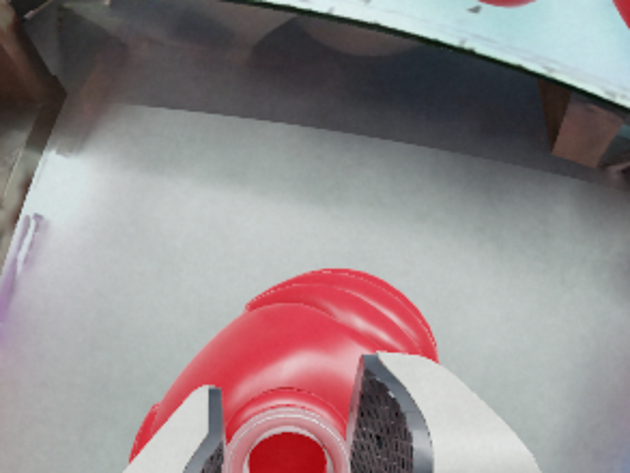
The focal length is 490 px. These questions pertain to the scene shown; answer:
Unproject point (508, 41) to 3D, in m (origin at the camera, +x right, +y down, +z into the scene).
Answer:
(0.091, -0.090, 0.207)

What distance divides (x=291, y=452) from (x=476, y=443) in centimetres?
5.7

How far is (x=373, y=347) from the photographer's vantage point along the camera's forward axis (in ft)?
0.414

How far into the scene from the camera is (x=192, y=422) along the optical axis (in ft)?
0.266

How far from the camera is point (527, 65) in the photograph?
204 millimetres

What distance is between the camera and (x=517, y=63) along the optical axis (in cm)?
20.4

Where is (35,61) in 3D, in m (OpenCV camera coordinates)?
(-0.170, -0.108, 0.256)

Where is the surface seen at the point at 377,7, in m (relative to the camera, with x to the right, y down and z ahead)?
(0.029, -0.103, 0.207)

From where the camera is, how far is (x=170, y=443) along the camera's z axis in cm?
7.6

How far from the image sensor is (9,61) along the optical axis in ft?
0.762

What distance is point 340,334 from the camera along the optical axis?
0.127 m

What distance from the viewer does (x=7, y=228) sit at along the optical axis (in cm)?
26.5

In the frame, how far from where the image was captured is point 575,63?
0.683 feet
